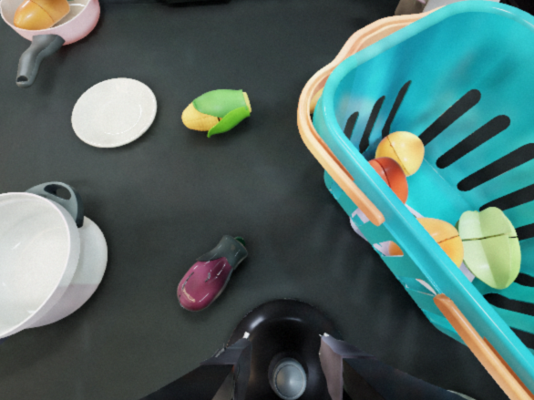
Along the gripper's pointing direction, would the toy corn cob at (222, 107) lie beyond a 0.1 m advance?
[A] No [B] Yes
[B]
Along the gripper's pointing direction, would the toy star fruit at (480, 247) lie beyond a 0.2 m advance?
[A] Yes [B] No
[B]
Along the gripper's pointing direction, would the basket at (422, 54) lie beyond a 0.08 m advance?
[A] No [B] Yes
[B]
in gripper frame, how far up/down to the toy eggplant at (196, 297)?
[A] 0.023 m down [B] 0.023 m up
[A]
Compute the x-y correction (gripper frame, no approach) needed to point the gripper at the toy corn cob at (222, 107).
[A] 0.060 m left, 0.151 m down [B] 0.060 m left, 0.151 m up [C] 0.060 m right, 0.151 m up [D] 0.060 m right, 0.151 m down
[B]
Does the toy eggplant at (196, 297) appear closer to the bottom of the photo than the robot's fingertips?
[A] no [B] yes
[A]
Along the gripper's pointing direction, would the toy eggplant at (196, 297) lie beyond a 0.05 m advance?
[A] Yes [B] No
[A]
